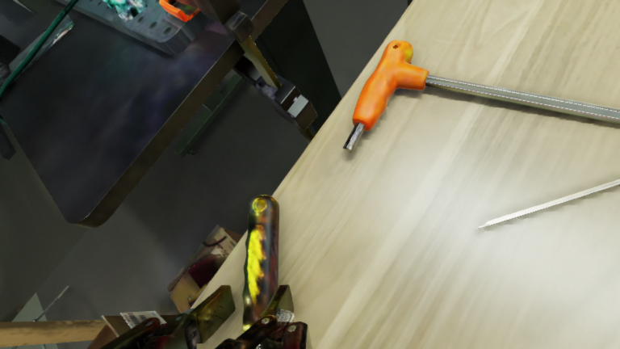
1. Please determine how far apart point (408, 55) and the digital caliper at (588, 191) are.
166 mm
2. Please tell me whether point (409, 73) or point (175, 345) is farther from the camera.
point (409, 73)
3. Along the viewing direction, how far away is the digital caliper at (588, 191)?
179 mm
4. Measure how far point (273, 265) and point (409, 73) are from each other.
196 mm
5. Estimate the camera's range to point (390, 44).
264 mm
6. Is point (408, 55) nearer than 600 mm to the camera or not? True or false?
true
7. distance camera point (273, 265)
225 mm
